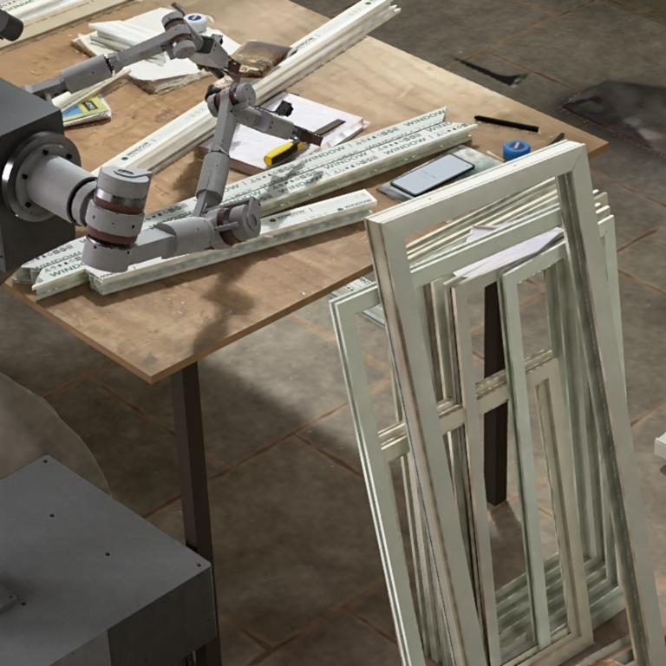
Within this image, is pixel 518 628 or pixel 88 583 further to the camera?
pixel 518 628

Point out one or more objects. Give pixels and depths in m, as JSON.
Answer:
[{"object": "window sash", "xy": [513, 318], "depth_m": 4.463}]

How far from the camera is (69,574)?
456.3 centimetres

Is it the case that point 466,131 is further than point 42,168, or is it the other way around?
point 466,131

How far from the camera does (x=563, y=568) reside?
4.82 meters

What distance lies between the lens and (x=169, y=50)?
460.4 cm

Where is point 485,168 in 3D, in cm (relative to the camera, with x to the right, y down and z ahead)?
(32.6, -35.2, 474.8)

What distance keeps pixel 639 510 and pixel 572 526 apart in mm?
192

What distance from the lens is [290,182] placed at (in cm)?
466.0

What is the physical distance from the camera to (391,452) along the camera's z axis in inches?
172.95

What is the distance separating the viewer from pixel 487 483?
5.33 m

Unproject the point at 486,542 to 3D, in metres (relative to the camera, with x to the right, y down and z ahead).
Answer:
(0.321, 0.439, 4.651)

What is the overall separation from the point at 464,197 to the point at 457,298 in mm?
238

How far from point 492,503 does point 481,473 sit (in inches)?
31.02

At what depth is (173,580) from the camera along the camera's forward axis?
4536 millimetres

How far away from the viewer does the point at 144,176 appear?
384.9cm

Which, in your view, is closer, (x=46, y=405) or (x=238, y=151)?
(x=238, y=151)

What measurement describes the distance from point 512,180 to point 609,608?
3.876ft
